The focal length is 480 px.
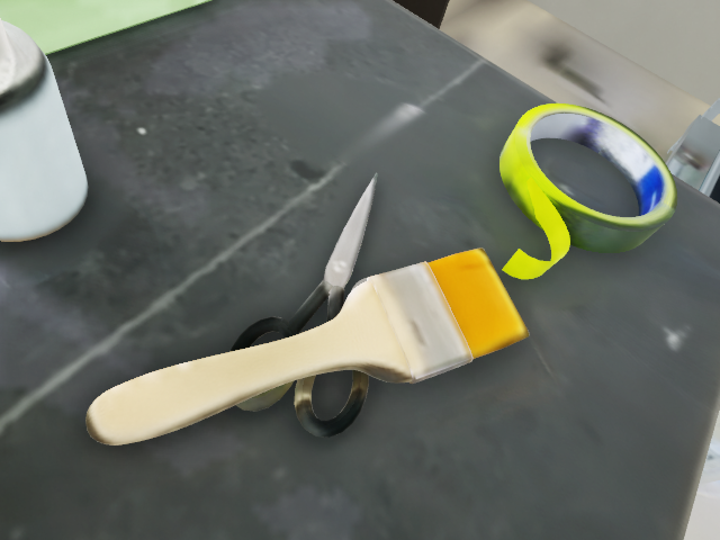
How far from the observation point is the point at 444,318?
19.1 cm

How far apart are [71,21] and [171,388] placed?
0.229m

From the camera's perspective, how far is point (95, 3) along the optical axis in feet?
0.920

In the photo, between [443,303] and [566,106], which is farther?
[566,106]

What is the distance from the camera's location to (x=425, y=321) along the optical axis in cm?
18.9

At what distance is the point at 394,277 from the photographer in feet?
0.643

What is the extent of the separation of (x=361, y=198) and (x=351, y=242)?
0.028 m

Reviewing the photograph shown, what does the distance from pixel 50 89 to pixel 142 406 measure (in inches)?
4.31

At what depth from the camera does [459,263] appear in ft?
0.680

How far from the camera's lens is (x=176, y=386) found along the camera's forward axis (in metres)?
0.160

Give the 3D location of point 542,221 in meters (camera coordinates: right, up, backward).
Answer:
(0.095, 0.025, -0.251)

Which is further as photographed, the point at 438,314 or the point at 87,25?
the point at 87,25

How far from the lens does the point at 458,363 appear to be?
18.5cm

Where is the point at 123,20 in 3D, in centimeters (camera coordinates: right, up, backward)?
(-13.6, 14.3, -27.7)

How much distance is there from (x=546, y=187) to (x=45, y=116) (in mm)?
218

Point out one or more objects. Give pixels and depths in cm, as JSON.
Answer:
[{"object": "wooden paint brush", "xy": [468, 322], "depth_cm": 19.4}, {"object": "scissors", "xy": [340, 260], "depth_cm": 21.3}, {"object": "yellow tape roll", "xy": [659, 181], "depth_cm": 27.0}]

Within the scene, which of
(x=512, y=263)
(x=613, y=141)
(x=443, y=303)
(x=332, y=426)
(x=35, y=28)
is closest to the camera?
(x=332, y=426)

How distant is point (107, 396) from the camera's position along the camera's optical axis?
0.156 metres
